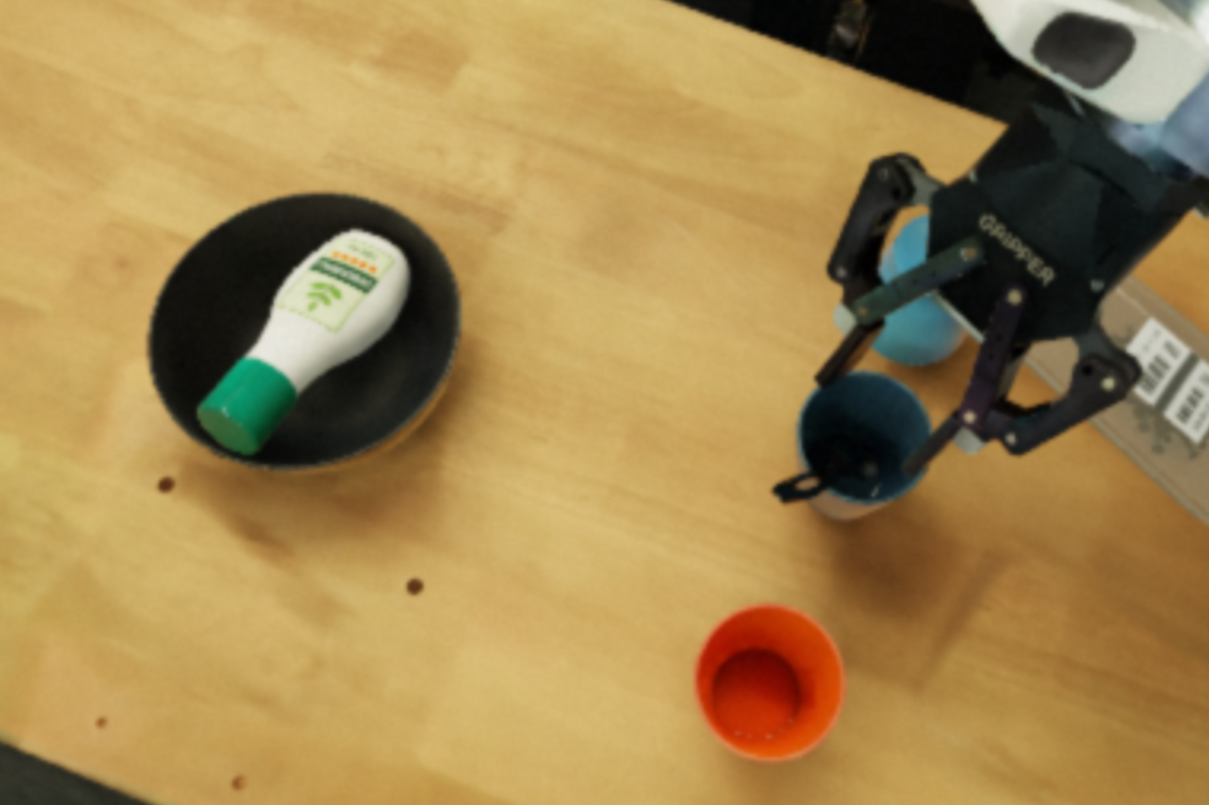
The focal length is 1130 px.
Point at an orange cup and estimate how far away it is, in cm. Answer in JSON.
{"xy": [761, 711], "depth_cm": 63.8}
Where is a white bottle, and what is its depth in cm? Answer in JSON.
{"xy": [332, 319], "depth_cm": 63.5}
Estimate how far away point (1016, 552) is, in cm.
69.1
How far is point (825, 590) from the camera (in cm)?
67.2
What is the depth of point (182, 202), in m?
0.73
